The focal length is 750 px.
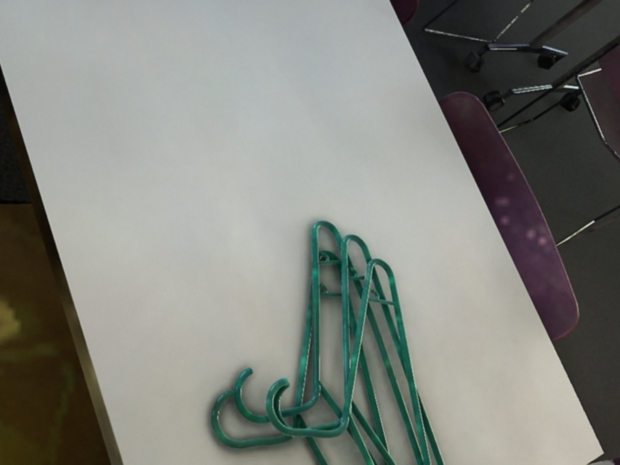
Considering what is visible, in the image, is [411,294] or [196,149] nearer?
[196,149]

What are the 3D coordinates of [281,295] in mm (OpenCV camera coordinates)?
(-35, 77, 917)

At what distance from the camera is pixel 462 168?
49.86 inches

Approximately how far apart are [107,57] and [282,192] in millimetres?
277

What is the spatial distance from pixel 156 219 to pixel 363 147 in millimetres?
395

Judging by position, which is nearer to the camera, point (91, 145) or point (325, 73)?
point (91, 145)

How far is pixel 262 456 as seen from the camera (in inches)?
31.67

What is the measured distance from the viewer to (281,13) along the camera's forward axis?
116.0 cm

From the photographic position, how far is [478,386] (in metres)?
1.055

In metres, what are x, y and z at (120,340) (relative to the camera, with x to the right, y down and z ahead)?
(-0.194, 0.110, 0.766)

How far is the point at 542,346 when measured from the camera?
118.2 centimetres

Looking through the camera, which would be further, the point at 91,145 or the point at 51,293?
the point at 51,293

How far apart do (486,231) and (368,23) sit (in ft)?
1.338

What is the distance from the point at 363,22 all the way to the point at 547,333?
61.0 centimetres

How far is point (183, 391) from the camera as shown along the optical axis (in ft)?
2.569

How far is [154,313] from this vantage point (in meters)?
0.803

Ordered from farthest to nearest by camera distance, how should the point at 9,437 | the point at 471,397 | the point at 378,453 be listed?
the point at 471,397 > the point at 9,437 > the point at 378,453

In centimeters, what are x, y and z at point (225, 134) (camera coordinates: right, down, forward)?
(-11.0, -12.9, 97.9)

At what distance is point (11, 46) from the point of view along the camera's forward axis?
84.3 cm

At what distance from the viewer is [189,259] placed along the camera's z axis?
2.819 ft

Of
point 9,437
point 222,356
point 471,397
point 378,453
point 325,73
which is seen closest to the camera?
point 222,356

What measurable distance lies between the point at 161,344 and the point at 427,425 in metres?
0.357

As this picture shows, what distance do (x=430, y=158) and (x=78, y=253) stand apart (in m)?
0.639
